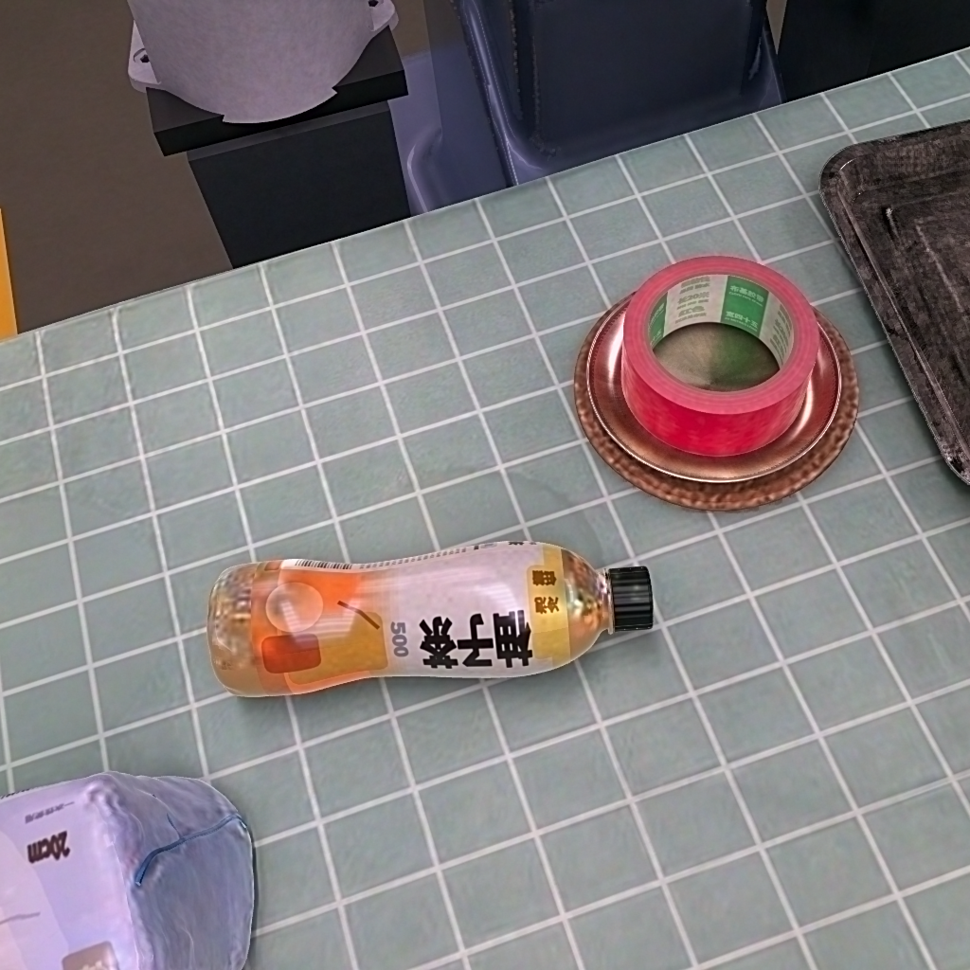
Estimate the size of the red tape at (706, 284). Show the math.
Actual size ≈ 11.0 cm
Edges: (691, 452), (740, 258)
Apparent size = √((740 - 691)² + (452 - 258)²) = 200 px
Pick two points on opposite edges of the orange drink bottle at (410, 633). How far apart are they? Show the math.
Actual size ≈ 5.6 cm
Edges: (404, 558), (414, 676)
Apparent size = √((414 - 404)² + (676 - 558)²) = 118 px
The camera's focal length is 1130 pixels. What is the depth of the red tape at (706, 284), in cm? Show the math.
Distance from the camera = focal length × actual size / apparent size = 1130 × 11.0 / 200 = 62.1 cm
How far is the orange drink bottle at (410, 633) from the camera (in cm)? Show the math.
Distance from the camera = focal length × actual size / apparent size = 1130 × 5.6 / 118 = 53.6 cm
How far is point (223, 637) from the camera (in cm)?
52.2
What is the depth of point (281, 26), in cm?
70.5
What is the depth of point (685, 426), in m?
0.590
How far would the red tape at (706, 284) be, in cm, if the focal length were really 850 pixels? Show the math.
Distance from the camera = focal length × actual size / apparent size = 850 × 11.0 / 200 = 46.8 cm
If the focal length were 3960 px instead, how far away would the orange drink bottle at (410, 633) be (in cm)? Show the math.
Distance from the camera = focal length × actual size / apparent size = 3960 × 5.6 / 118 = 187.9 cm
